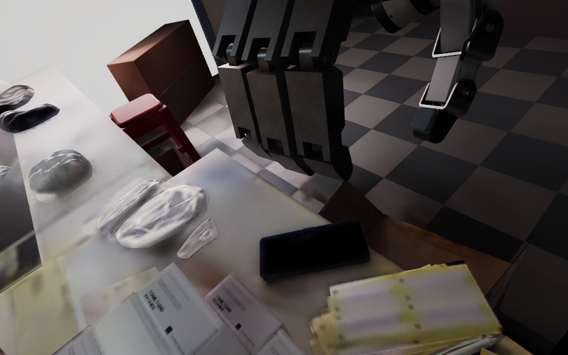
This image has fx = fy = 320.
**Question:** Tell me which of the black phone at pixel 341,237 and the yellow-edged label sheet at pixel 390,312 is more distant from the lens.
**Answer:** the black phone

**Question:** Calculate the distance from the white box at pixel 178,323 to the yellow-edged label sheet at pixel 390,312.
**Answer:** 10.5 inches

**Question:** Depth of pixel 400,243 from the viewer?
**Answer:** 43.8 inches

**Question:** Pixel 152,326 and the black phone at pixel 341,237: distance?
**Answer:** 12.0 inches

